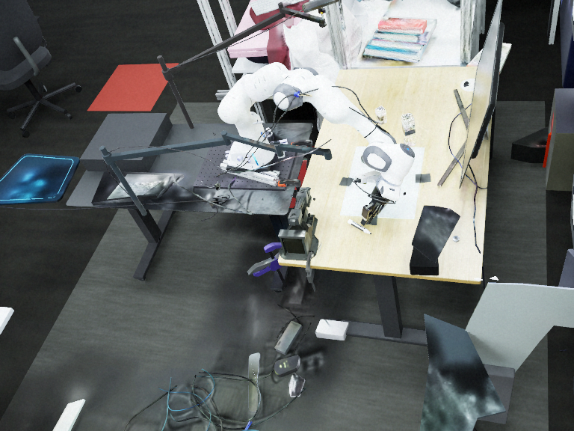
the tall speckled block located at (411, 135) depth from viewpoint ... 2.43 m
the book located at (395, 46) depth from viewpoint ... 2.94 m
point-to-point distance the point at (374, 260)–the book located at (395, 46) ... 1.34 m
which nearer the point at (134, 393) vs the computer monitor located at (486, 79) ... The computer monitor located at (486, 79)
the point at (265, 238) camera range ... 3.31 m
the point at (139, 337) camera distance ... 3.07 m
